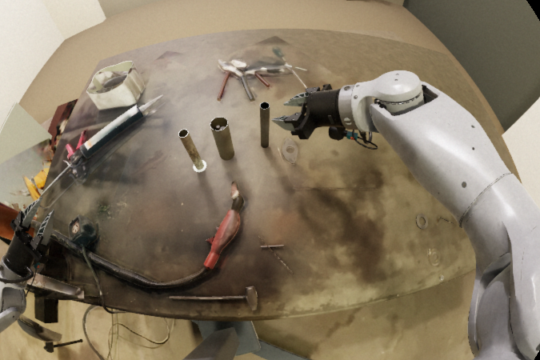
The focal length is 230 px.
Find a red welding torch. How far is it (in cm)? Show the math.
Pixel: (222, 238)
Edge pixels: (207, 267), (240, 193)
Span in pixels = √((240 - 207)² + (267 - 193)²) = 81 px
Physical span ≈ 18.5 cm
Depth = focal length × physical span / span in pixels = 230 × 18.5 / 81 = 52.5 cm
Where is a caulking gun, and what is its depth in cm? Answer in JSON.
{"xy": [87, 151], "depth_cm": 59.1}
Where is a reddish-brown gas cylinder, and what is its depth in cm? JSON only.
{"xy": [1, 213], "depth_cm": 44.1}
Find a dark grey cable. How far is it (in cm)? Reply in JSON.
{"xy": [128, 274], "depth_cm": 46.2}
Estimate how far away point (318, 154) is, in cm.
60.3
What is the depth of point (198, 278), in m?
0.49
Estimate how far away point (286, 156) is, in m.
0.60
